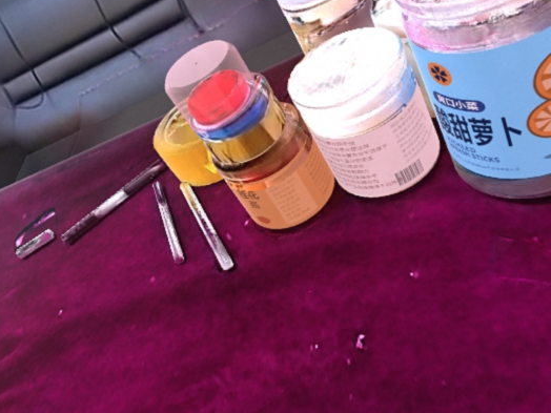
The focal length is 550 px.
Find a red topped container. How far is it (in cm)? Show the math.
Pixel: (219, 78)
Edge pixels: (176, 106), (245, 65)
Apparent size = sqrt((245 - 176)**2 + (106 - 65)**2) = 80 px
Physical size ~ 6.0 cm
Distance from the camera = focal length * physical size / apparent size = 550 * 6.0 / 80 = 41.2 cm
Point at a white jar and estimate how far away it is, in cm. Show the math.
Pixel: (383, 142)
Edge pixels: (327, 162), (429, 114)
Apparent size = sqrt((429 - 327)**2 + (162 - 114)**2) = 113 px
Physical size ~ 8.6 cm
Distance from the camera = focal length * physical size / apparent size = 550 * 8.6 / 113 = 41.9 cm
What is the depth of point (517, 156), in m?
0.348
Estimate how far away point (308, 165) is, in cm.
44.3
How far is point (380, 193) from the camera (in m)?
0.437
